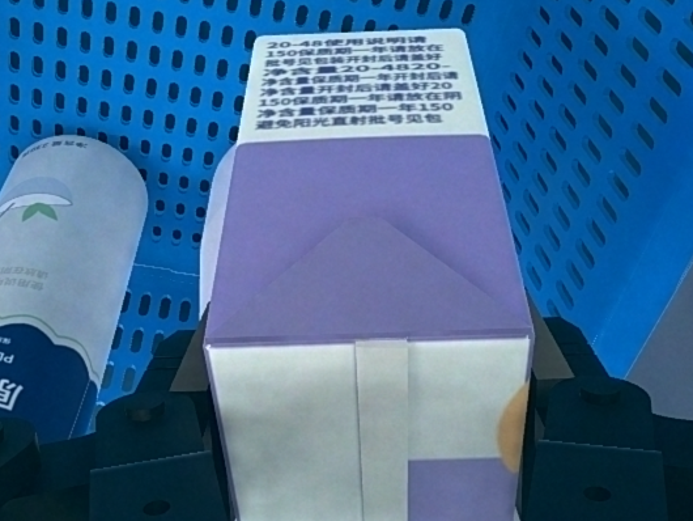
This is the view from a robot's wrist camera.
Q1. Please tell me whether the spot at pixel (304, 117) or the spot at pixel (234, 483) is farther from the camera. Reply in plain English.
A1. That would be the spot at pixel (304, 117).

Q2. Tell me the distance from the viewpoint to the spot at pixel (484, 130). Reply in plain English.
A2. The camera is 14.4 cm from the spot at pixel (484, 130).

Q3. Give me the range from the camera to the spot at pixel (284, 16). Reply in plain English.
A3. About 30.1 cm.

Q4. Report the point-to-point distance between the spot at pixel (221, 37) and the spot at pixel (651, 94). Reply in plain English.
A4. Looks like 14.3 cm.

Q5. Depth reading at the spot at pixel (221, 37)? Reply in plain English.
A5. Its depth is about 30.6 cm.

Q6. Who is nearer to the camera, the spot at pixel (651, 94) or the spot at pixel (371, 292)? Reply in plain English.
A6. The spot at pixel (371, 292) is closer.

